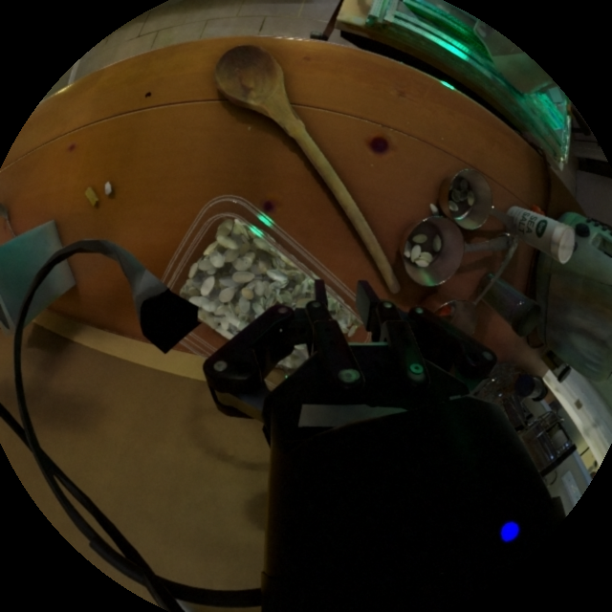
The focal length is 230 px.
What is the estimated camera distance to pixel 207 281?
18.5 centimetres

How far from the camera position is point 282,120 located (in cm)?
15.0

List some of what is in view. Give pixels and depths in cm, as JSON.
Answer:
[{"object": "wooden spoon", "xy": [255, 91], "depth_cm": 13.6}, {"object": "measuring cup", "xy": [430, 277], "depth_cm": 21.6}, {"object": "white canister", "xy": [538, 232], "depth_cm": 14.7}]

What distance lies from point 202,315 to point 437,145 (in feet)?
0.954

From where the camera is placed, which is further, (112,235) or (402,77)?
(112,235)

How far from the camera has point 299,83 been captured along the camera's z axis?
0.140 m

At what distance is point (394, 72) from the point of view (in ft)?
0.421

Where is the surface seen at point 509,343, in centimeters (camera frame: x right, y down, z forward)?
(37.3, 6.9, 30.5)

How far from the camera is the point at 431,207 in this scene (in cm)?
19.8

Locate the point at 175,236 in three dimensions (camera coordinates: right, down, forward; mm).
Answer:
(-140, -74, 213)

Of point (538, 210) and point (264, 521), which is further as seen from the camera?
point (538, 210)

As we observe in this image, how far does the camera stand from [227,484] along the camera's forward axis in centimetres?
16.6

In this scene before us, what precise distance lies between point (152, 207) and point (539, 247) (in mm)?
424

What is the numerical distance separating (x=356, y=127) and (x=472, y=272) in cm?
21.6

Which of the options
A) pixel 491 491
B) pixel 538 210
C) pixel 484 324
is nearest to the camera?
pixel 491 491

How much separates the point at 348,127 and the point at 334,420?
0.223 metres

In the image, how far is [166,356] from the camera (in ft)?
0.892

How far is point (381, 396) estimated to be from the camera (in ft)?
0.233
